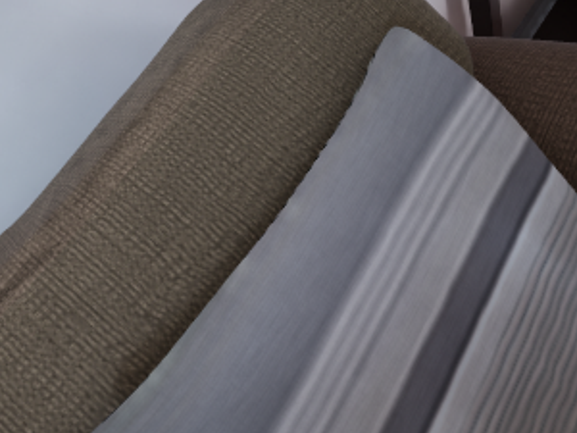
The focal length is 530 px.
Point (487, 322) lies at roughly 0.33 meters from the camera.
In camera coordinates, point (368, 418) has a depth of 0.30 meters.
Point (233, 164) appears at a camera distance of 0.36 meters.
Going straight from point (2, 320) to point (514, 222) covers 0.33 meters.
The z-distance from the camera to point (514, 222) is 0.36 meters.
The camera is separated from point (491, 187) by 0.36 meters.
